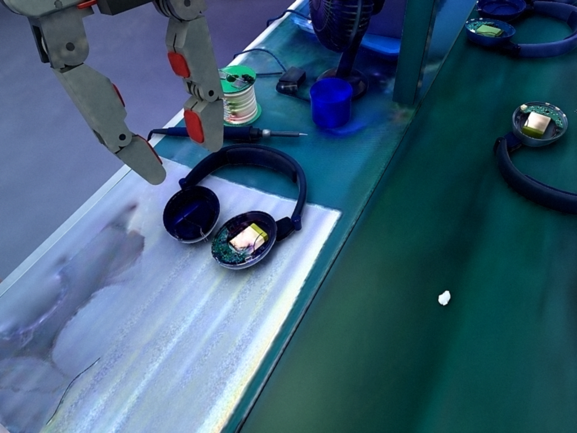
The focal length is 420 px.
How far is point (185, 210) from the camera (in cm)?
52.3
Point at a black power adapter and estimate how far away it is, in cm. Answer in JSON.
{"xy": [289, 85], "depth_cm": 66.9}
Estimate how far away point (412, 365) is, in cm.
39.8
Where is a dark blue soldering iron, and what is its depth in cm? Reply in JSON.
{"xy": [238, 133], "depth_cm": 60.1}
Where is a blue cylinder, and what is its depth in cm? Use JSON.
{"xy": [328, 93], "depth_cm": 59.3}
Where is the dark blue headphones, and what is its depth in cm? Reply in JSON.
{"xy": [196, 204], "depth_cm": 53.0}
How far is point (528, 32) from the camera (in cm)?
73.9
